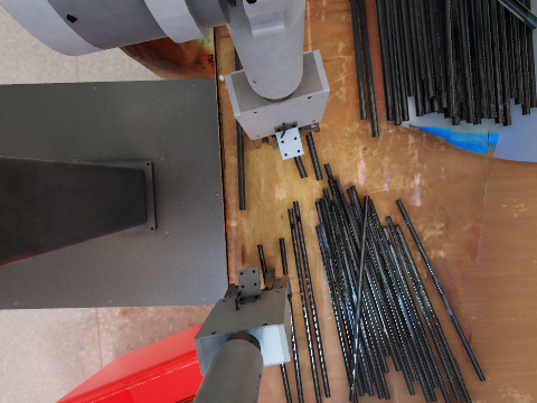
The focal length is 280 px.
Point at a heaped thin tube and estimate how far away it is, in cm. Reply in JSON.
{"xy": [328, 279], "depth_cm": 48.8}
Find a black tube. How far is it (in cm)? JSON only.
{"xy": [458, 61], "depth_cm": 45.0}
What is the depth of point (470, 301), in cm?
49.9
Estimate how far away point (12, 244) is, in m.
0.361
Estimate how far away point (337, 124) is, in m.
0.478
